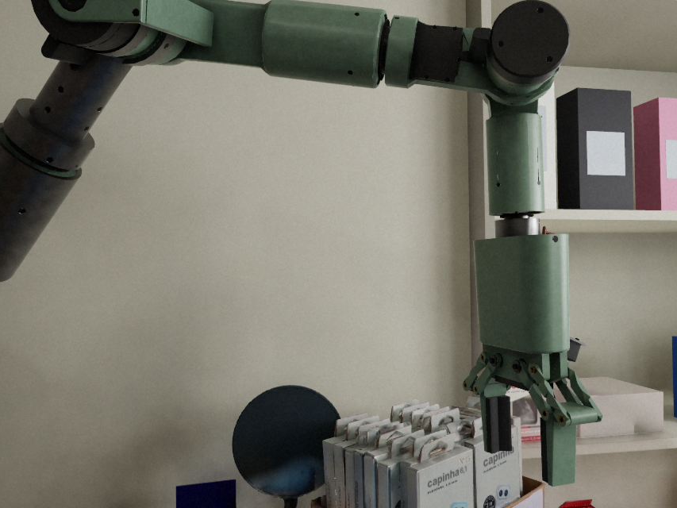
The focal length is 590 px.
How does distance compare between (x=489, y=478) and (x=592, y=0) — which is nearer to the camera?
(x=489, y=478)

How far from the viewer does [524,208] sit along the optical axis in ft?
1.586

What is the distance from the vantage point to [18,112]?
468 millimetres

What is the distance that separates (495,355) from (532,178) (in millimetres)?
155

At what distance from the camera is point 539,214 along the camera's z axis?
0.847 m

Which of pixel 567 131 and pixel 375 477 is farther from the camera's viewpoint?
pixel 567 131

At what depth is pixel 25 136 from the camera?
1.534 ft

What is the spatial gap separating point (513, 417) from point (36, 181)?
0.582 meters

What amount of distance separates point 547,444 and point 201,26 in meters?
0.428

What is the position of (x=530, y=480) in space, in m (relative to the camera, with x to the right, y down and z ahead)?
(0.238, 0.280, 0.729)

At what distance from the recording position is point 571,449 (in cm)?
45.5

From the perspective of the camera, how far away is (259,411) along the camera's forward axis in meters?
0.705

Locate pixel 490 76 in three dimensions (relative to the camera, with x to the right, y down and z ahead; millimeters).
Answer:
(120, -141, 468)

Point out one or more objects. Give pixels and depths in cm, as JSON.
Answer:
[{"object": "dark round disc", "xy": [295, 424], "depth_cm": 71.0}, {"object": "phone case pack", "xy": [337, 459], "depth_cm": 64.4}]

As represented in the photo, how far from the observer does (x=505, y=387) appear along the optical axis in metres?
0.548

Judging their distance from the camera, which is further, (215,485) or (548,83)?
(215,485)

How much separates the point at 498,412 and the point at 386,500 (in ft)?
0.475

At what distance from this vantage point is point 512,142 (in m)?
0.486
